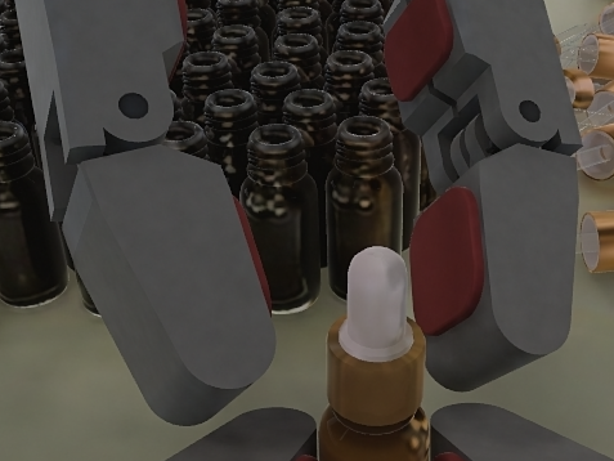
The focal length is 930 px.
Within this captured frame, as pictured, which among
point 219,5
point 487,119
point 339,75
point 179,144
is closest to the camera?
point 487,119

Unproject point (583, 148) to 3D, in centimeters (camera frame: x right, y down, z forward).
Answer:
(10.6, -3.1, 35.6)

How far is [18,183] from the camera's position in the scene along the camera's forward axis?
28.2 centimetres

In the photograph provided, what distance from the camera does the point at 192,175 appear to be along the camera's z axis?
18.3 cm

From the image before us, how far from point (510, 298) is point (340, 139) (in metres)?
0.092

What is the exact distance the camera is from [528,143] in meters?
0.215

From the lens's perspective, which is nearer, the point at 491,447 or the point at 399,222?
the point at 491,447

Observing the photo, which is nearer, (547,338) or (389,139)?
(547,338)

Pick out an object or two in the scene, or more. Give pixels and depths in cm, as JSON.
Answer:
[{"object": "dark glass bottle", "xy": [357, 228], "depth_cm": 28.0}, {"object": "dropper cap", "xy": [397, 375], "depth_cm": 17.8}]

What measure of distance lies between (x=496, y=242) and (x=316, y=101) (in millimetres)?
111

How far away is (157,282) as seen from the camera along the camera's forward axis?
17.2cm

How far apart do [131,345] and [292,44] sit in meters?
0.175

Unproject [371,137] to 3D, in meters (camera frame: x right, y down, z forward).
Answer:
(0.019, -0.027, 0.268)

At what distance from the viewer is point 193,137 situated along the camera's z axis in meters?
0.272

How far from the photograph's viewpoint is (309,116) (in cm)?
28.6

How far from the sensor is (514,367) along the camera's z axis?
20.4 centimetres

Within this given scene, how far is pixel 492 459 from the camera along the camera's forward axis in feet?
0.608

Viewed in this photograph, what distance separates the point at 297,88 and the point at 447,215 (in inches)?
4.45
